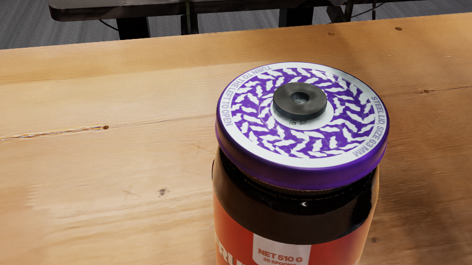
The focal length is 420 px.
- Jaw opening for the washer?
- 2.0 centimetres, roughly.
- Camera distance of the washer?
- About 15.6 centimetres.
